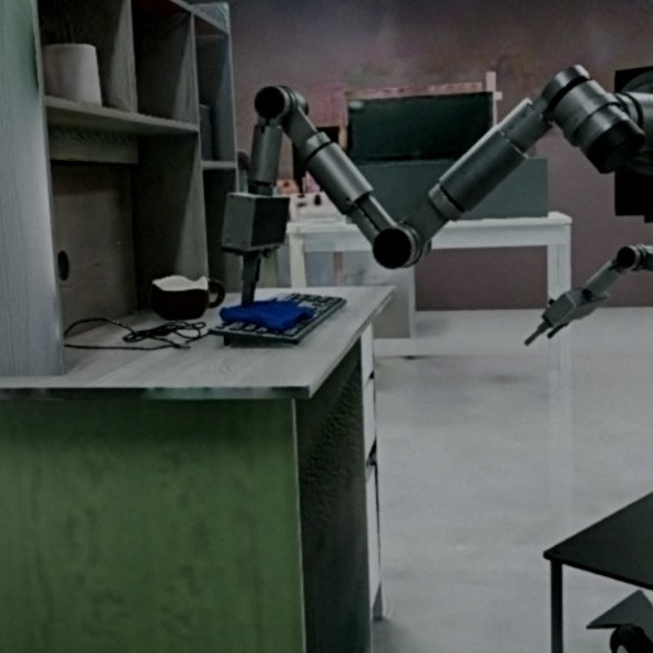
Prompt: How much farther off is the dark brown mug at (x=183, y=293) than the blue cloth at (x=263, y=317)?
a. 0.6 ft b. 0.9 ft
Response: b.

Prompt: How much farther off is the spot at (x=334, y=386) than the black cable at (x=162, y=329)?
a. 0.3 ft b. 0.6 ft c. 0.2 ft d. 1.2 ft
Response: d.

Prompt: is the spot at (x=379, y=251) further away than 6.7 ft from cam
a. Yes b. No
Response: b.

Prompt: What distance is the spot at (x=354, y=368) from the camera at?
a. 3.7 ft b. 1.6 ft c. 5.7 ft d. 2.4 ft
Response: c.

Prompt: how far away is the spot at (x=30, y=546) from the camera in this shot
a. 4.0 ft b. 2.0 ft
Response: a.

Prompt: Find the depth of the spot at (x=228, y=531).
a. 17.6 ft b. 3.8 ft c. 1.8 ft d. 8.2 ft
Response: b.

